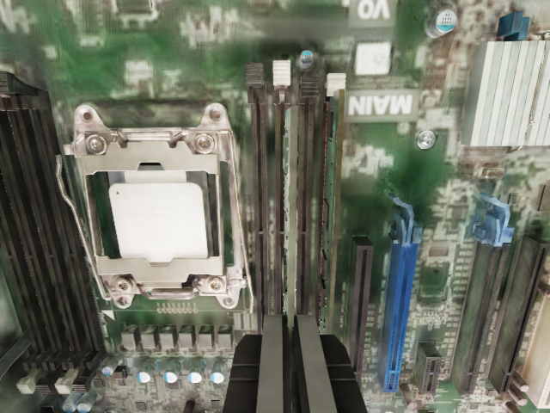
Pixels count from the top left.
How far from the camera would you say the surface at (534, 176) is?
(A) 3.4 in
(B) 5.4 in
Answer: (B)
Give me the depth of the green ram stick @ (293, 127).
(A) 2.5 in
(B) 1.8 in
Answer: (A)
Camera distance of the surface at (326, 292)?
(A) 2.5 in
(B) 5.0 in
Answer: (B)
What's the distance from my viewpoint to the silver cpu @ (152, 205)?
(A) 1.5 in
(B) 2.8 in
(C) 5.3 in
Answer: (C)
Check whether the distance from the camera to the surface at (215, 292) exceeds 3 in.
(A) No
(B) Yes
Answer: (B)
How far from the camera would you say the surface at (187, 255) is?
(A) 5.6 in
(B) 3.6 in
(C) 8.6 in
(D) 13.3 in
Answer: (A)
